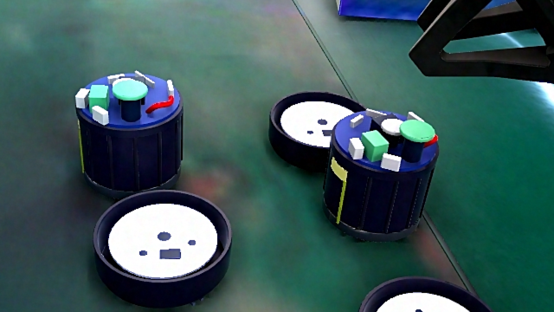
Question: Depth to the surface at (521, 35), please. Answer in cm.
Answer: 61.0

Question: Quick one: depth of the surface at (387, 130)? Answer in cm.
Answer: 35.1

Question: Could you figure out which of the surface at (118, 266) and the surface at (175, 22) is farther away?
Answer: surface at (175, 22)

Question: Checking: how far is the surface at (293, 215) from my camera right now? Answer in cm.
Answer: 38.9

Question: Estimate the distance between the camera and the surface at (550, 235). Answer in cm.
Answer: 39.3

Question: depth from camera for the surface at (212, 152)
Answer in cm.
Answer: 43.1

